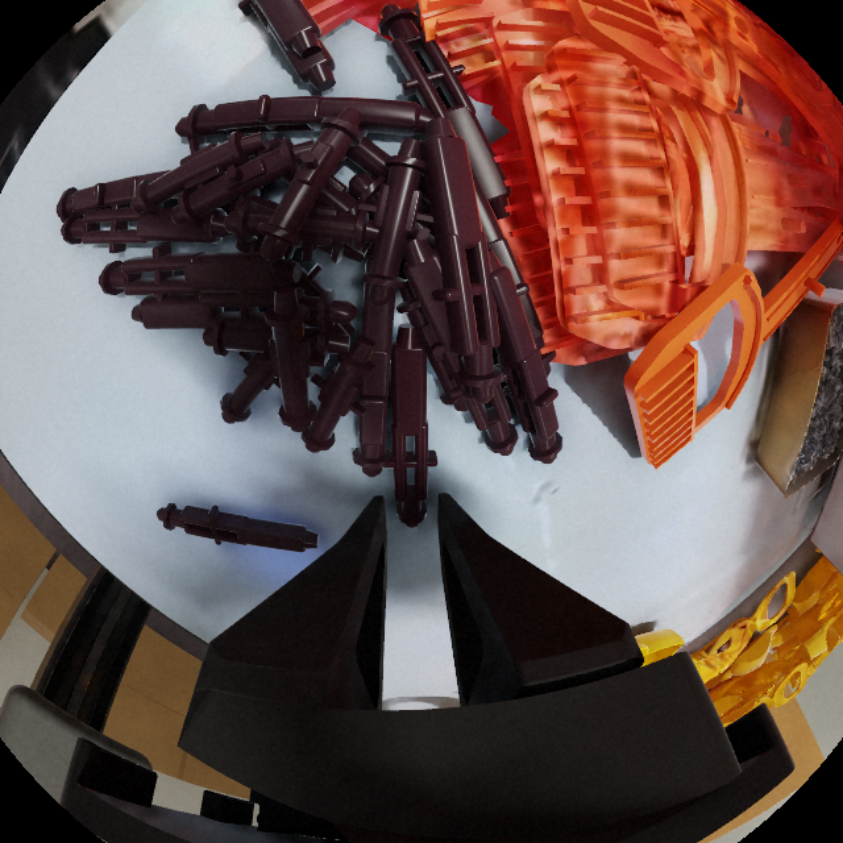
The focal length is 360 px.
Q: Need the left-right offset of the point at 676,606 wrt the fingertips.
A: To be in line with the point at 676,606, the fingertips should slide 18.0 cm to the right.
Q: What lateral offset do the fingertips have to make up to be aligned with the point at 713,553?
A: For the fingers to line up with the point at 713,553, the hand should shift 18.0 cm to the right.
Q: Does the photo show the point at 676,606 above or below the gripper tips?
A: The point at 676,606 appears below the gripper tips in the photo.
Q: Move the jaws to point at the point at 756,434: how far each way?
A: To aim the arm at the point at 756,434, jog it 16.0 cm to the right and 1.8 cm up.
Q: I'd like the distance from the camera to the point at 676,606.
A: The image puts the point at 676,606 at a depth of 18.5 cm.
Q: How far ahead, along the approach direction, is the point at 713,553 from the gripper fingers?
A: The forward distance from the fingertips along the gripper's axis to the point at 713,553 is 0.6 cm.
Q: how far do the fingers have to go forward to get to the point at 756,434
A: For the fingertips to be even with the point at 756,434, the arm must advance 0.6 cm.
